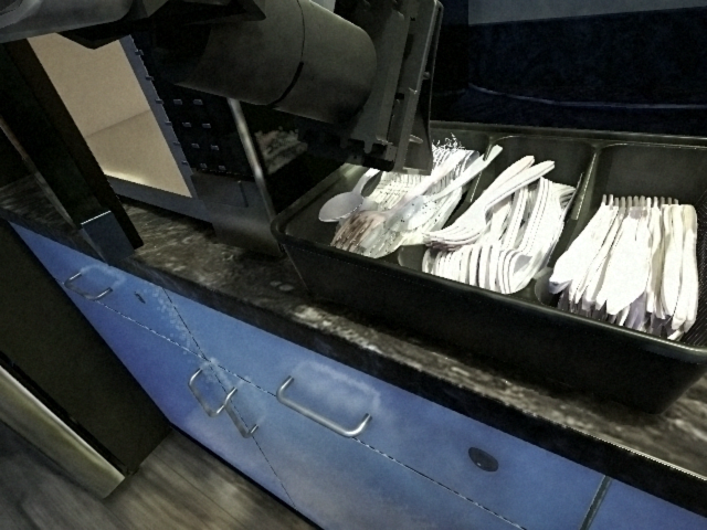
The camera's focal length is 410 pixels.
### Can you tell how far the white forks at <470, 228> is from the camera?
325 mm

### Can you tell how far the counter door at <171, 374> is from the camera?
786 mm

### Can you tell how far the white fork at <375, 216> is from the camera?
325 mm

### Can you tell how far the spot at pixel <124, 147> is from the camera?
651 mm

